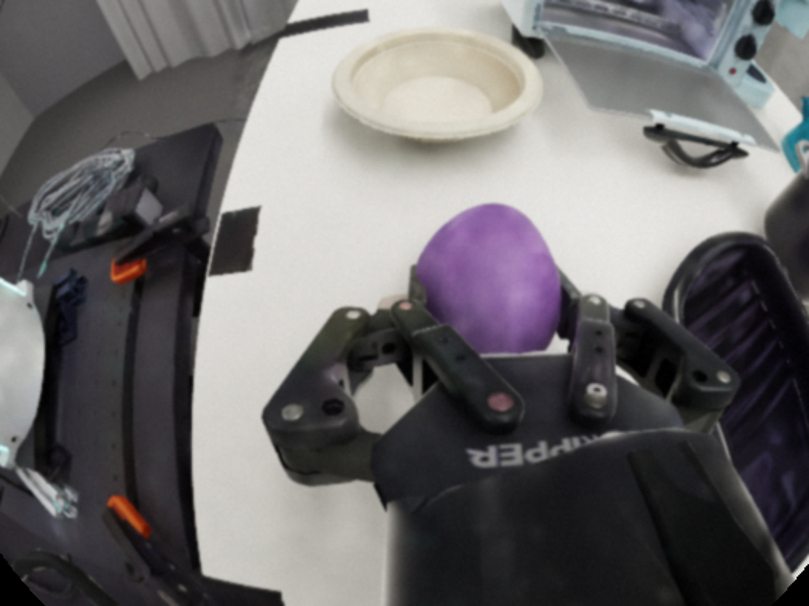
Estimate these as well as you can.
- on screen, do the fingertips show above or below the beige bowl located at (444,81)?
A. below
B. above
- A.
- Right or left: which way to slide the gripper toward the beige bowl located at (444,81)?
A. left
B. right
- A.
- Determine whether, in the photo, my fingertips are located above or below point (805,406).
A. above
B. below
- A.
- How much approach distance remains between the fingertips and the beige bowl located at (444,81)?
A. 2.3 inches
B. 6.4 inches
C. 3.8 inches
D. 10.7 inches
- B.
